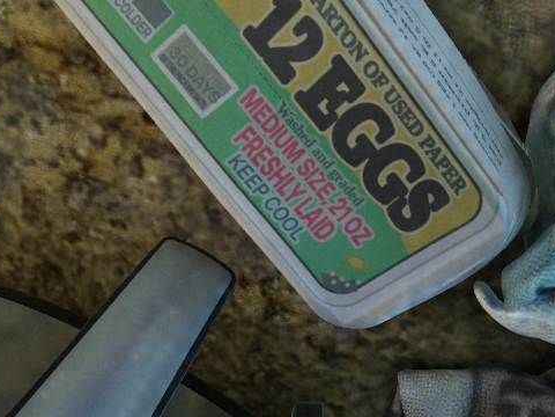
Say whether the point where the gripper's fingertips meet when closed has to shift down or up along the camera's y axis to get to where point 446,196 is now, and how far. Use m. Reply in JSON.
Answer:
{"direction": "up", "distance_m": 0.060}

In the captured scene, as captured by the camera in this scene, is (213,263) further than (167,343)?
Yes

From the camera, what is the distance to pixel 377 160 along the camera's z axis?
21.9 cm

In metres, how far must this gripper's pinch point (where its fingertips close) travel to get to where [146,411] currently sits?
0.085

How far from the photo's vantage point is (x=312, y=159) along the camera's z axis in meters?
0.224

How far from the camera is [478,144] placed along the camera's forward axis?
0.687ft

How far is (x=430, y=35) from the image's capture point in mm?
218

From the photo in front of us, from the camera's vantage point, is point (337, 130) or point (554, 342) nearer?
point (337, 130)

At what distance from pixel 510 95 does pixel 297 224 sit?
0.353 feet

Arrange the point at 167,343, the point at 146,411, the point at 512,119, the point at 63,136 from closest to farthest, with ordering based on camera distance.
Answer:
1. the point at 146,411
2. the point at 167,343
3. the point at 512,119
4. the point at 63,136

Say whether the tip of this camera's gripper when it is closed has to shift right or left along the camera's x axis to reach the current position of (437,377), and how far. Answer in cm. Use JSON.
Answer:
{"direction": "right", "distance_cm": 3.5}

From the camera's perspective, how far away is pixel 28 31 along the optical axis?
298mm

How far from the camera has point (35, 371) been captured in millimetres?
251

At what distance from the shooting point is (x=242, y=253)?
0.316 m

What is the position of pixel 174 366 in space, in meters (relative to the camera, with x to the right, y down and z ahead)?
(-0.033, 0.050, 0.206)

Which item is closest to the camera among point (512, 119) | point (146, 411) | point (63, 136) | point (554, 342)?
point (146, 411)

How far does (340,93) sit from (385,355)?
0.158 m

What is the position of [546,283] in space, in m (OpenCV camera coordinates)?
(0.094, 0.026, 0.221)

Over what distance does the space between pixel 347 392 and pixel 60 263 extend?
0.165 metres

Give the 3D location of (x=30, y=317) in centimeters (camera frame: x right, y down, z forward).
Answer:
(-10.6, 4.7, 27.8)

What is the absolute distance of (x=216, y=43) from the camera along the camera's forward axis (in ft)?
0.705

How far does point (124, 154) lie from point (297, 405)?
0.192 metres

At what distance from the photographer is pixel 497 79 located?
262mm

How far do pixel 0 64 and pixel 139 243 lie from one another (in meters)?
0.107

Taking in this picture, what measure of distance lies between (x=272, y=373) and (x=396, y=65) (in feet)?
0.633

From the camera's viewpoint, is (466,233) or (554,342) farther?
(554,342)

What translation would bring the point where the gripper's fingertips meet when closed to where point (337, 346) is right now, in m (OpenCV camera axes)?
(-0.011, 0.014, 0.166)
